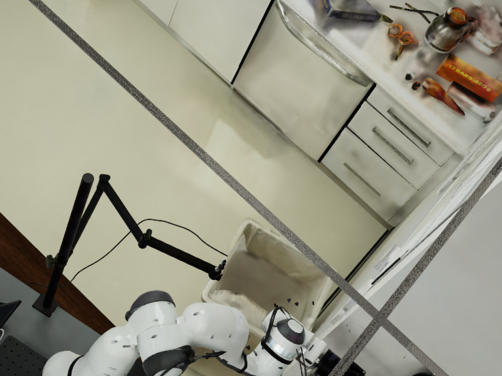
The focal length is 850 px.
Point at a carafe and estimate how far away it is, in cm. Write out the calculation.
Position in the image: (436, 37)
Endpoints: (430, 48), (465, 13)
Apparent size = sqrt((465 - 430)**2 + (48 - 13)**2) = 49 px
True size ~ 21.9 cm
Depth = focal length * true size / apparent size = 850 * 21.9 / 49 = 379.9 cm
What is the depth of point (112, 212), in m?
3.803
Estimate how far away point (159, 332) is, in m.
1.965
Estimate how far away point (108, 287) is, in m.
3.610
